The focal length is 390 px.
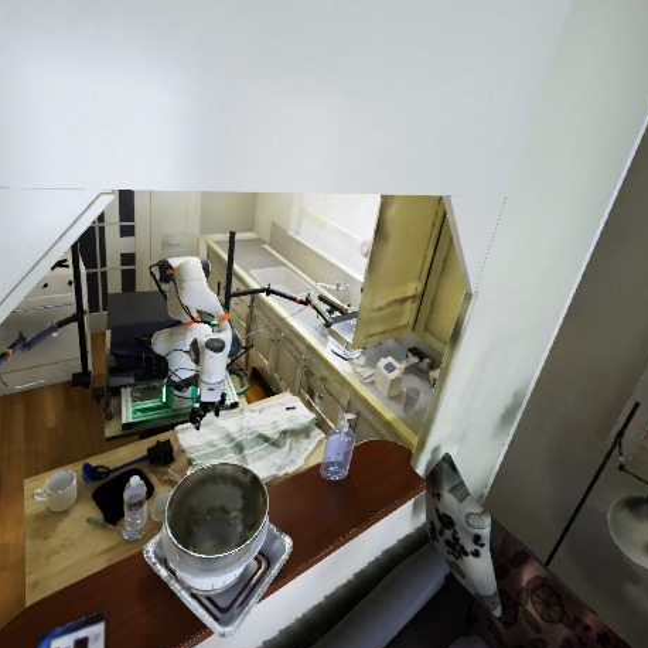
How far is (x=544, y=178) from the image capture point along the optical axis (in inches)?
43.26

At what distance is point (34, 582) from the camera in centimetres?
127.6

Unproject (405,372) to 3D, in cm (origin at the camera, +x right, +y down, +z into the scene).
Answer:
(50.6, 24.2, 238.9)

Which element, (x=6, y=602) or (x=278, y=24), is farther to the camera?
(x=6, y=602)

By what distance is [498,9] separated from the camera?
67.7cm

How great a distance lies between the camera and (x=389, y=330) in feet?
6.577

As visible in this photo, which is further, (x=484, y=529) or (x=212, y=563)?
(x=484, y=529)

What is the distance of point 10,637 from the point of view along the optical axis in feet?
3.406

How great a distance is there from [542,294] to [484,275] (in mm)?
517

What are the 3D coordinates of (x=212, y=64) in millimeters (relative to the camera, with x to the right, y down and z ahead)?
(-146, -353, 473)

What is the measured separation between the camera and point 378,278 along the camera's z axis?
1.752 m

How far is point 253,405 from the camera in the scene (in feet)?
6.458

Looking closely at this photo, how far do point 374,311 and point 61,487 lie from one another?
1.336 meters

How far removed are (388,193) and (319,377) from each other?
1.874 m

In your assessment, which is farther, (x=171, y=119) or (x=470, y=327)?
(x=470, y=327)

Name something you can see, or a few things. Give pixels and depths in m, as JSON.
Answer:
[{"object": "foil tray", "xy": [275, 545], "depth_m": 1.241}, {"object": "cabinet door", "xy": [415, 217], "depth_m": 1.685}, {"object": "steel bowl", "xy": [217, 494], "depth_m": 1.236}]

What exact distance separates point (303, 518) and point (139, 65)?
130.4 cm

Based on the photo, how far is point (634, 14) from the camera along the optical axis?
94.6 centimetres
